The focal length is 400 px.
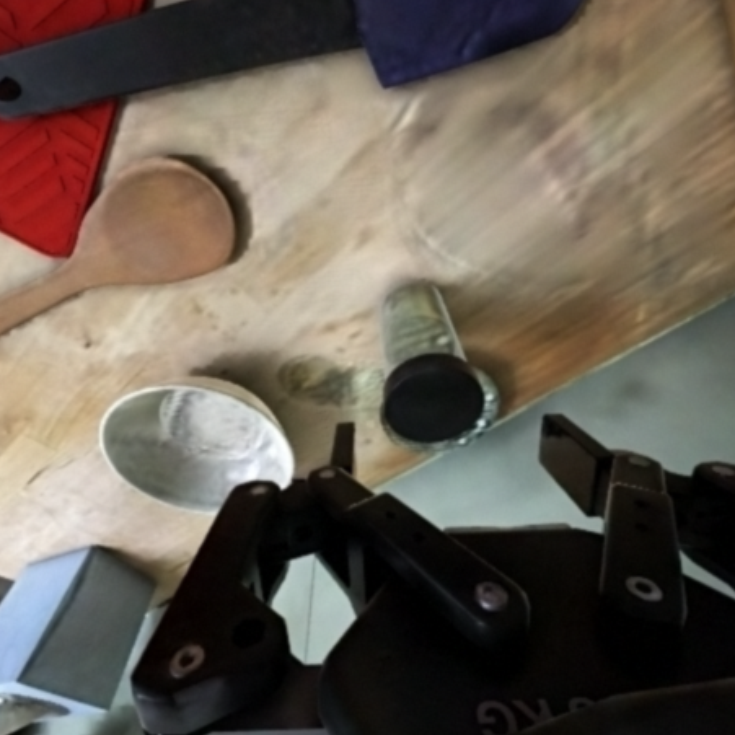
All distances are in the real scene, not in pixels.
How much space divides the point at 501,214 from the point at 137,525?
47.3 centimetres

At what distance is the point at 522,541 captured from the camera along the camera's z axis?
8.7 cm

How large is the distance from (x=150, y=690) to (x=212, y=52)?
24.3 centimetres

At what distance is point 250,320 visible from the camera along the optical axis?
0.288 meters

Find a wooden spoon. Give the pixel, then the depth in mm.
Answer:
(149, 202), 235 mm

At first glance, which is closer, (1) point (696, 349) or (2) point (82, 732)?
(1) point (696, 349)

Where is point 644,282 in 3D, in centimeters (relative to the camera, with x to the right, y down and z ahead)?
(19.2, -5.8, 28.2)

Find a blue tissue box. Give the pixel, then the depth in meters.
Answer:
(82,664), 0.395 meters

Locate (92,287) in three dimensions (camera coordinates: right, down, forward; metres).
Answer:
(-0.184, -0.053, 0.263)

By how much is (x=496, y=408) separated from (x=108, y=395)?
0.319 metres

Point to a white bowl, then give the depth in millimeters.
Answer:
(181,434), 340 millimeters

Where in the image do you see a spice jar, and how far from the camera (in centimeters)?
[424,328], 21.7 centimeters

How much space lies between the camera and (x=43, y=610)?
399 mm

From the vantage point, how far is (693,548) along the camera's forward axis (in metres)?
0.110

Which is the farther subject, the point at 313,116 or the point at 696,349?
the point at 696,349

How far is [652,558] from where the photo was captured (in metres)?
0.072

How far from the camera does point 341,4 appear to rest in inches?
7.36

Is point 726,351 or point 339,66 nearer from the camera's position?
point 339,66

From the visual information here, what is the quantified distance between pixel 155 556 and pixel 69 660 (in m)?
0.118

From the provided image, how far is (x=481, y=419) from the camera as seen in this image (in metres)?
0.324

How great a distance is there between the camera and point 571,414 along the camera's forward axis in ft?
1.050
